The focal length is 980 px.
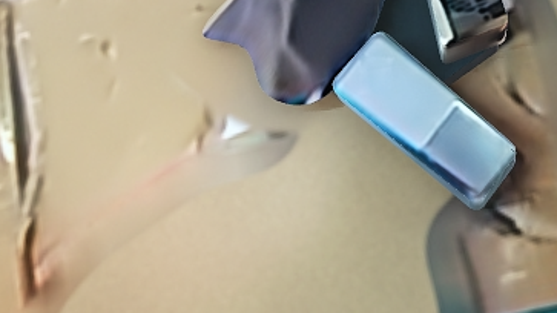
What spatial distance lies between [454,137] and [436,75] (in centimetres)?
5.6

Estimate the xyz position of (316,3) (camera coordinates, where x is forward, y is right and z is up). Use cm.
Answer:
(65.5, 2.6, 10.2)

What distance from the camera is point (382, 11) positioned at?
27.32 inches

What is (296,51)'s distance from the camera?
2.179 ft

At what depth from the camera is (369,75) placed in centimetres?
65.2

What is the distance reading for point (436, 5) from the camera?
65.3cm

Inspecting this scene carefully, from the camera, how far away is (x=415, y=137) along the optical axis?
641mm

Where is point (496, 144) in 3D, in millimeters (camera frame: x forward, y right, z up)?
(639, 144, 8)

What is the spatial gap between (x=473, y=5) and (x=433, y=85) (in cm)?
6.0

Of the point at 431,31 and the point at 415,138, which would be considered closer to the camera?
the point at 415,138

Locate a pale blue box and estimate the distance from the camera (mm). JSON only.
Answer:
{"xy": [407, 91], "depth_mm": 648}

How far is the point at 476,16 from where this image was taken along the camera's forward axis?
64.7 centimetres

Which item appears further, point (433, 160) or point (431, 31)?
point (431, 31)

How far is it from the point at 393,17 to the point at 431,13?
3.2 cm

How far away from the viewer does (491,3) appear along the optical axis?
0.647 meters

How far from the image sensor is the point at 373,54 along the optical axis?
2.147ft

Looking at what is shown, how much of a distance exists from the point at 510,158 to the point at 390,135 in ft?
0.264
